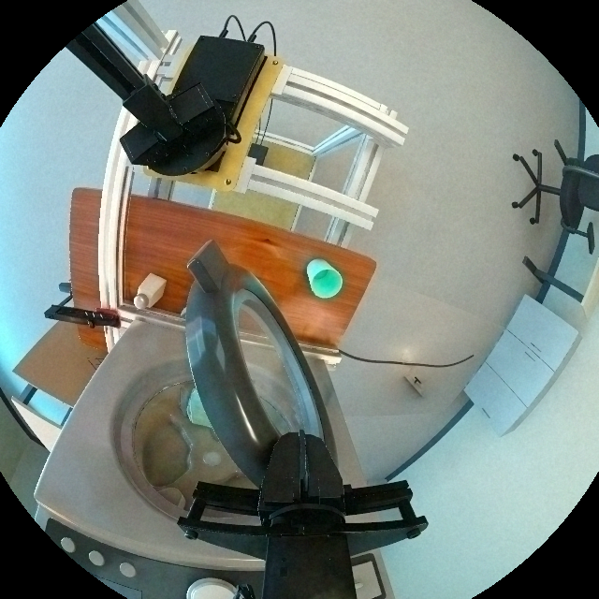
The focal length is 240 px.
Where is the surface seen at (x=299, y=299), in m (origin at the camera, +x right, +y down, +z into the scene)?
(0.001, 0.001, 0.440)

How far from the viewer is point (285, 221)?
0.949 metres

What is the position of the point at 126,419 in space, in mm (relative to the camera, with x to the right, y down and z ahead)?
(-225, 157, 224)

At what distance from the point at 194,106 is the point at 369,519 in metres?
0.454

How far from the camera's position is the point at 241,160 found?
0.895ft

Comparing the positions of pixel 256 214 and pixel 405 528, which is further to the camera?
pixel 256 214

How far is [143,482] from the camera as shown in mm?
167

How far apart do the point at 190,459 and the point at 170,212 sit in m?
0.396

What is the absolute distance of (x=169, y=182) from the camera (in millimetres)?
329

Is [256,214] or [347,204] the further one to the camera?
[256,214]

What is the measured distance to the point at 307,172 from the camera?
2.845 feet

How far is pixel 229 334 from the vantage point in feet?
0.423

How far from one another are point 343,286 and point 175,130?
368 mm

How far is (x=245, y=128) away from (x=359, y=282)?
1.074 ft

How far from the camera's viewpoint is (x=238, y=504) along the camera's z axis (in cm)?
7.2

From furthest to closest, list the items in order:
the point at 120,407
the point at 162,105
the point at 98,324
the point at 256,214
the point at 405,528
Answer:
the point at 256,214, the point at 98,324, the point at 120,407, the point at 162,105, the point at 405,528

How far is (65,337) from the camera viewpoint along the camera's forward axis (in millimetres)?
420
